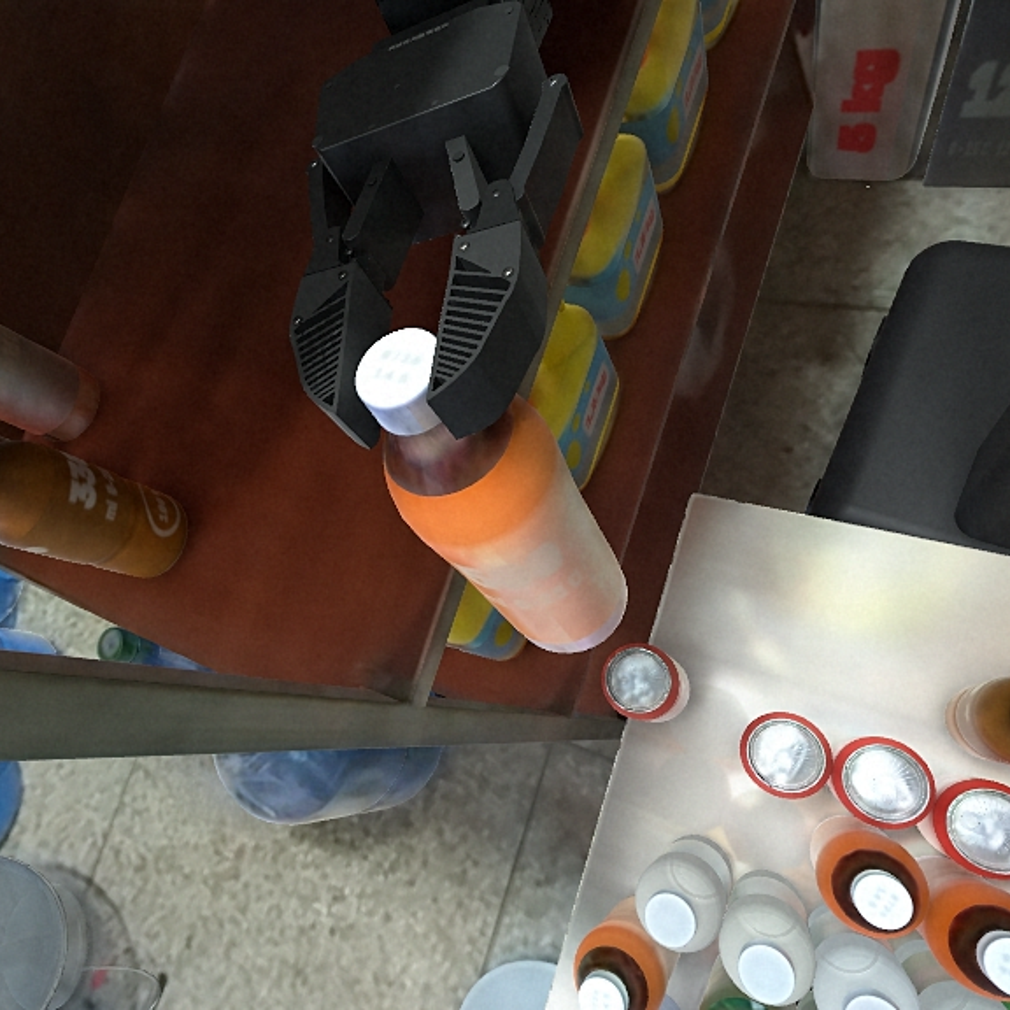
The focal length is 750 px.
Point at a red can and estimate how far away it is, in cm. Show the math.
Pixel: (651, 674)
Opposite edges: (645, 643), (645, 720)
Size in the image = 720 - 643 = 77 px
Actual size ≈ 6.4 cm
Depth = focal length * actual size / size in the image = 750 * 6.4 / 77 = 62.3 cm
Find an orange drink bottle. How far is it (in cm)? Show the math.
Pixel: (560, 581)
Opposite edges: (445, 560), (579, 492)
Size in the image = sqrt((579 - 445)^2 + (560 - 492)^2) = 150 px
Actual size ≈ 6.1 cm
Depth = focal length * actual size / size in the image = 750 * 6.1 / 150 = 30.5 cm
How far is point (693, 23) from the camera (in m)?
0.745
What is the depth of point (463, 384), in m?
0.215
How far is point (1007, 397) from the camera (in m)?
0.921
